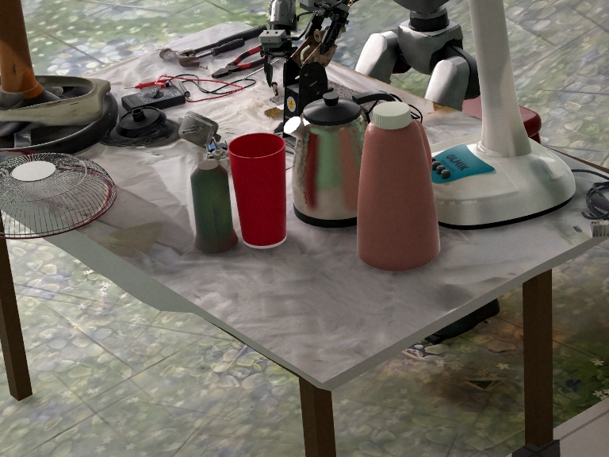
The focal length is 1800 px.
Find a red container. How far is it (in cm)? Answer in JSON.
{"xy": [266, 201], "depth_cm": 338.9}
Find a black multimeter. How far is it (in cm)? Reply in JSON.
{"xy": [167, 100], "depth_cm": 405.3}
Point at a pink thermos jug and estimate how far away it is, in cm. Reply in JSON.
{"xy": [398, 203], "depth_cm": 326.0}
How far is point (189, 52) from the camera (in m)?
4.271
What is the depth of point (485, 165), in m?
3.485
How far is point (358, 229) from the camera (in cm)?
335.0
